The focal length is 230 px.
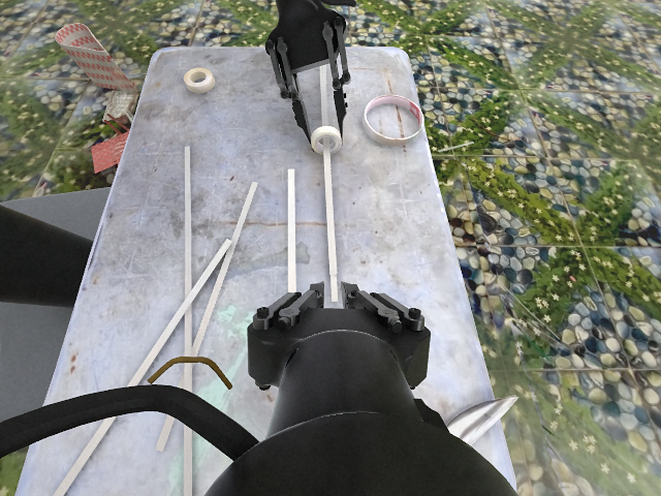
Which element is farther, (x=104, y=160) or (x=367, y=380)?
(x=104, y=160)

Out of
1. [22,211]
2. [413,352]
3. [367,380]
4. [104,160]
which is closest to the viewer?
[367,380]

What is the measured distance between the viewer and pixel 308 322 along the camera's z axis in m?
0.120

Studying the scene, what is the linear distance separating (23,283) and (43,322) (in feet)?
0.679

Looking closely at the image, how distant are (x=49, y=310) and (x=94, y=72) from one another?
1.086m

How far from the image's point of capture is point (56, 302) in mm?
384

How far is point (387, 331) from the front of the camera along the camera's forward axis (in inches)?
4.51

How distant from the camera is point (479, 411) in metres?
0.217

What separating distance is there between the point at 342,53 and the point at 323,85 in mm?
106

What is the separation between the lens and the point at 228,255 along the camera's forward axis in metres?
0.267

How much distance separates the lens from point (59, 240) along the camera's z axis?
36.0 cm

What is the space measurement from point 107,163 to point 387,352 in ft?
4.086

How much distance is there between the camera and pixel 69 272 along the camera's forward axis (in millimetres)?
370

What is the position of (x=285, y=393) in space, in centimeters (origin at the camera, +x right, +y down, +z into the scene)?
(-1.4, 4.4, 6.9)

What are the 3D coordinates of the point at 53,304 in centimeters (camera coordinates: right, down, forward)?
(-47.1, 9.6, 38.8)

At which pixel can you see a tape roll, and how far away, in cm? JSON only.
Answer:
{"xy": [189, 78], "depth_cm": 35.1}

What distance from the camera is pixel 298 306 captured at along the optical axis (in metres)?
0.126

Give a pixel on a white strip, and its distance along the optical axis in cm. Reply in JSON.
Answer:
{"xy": [213, 262], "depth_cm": 25.8}

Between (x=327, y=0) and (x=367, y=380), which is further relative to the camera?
(x=327, y=0)
